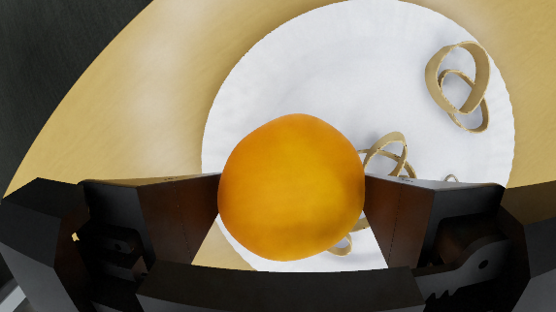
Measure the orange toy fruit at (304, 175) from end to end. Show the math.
Physical size ~ 6.6 cm
Opposite edges: (238, 242), (344, 136)
Size in the image = sqrt((344 - 238)**2 + (242 - 136)**2) = 150 px
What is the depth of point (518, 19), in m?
0.164
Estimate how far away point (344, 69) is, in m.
0.175
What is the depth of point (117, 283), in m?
0.060
